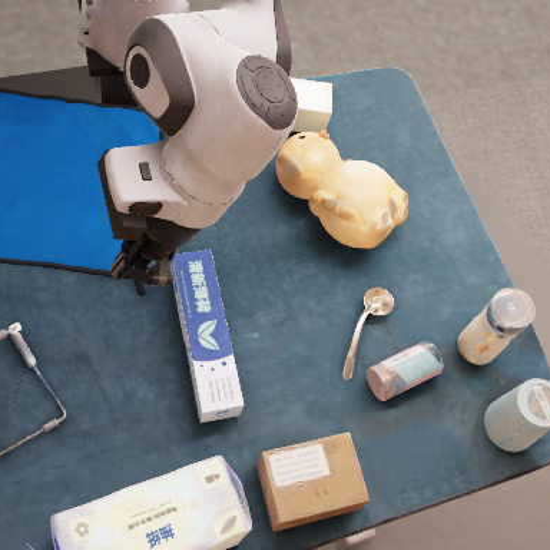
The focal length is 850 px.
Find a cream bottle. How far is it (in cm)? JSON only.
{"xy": [487, 343], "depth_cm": 116.1}
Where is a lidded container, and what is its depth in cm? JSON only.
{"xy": [516, 417], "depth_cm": 110.7}
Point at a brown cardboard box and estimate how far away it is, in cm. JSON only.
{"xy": [305, 490], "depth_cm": 104.3}
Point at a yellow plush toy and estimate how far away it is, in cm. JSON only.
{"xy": [357, 186], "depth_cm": 119.2}
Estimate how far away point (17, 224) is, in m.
1.181
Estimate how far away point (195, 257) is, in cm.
116.6
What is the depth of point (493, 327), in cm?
112.8
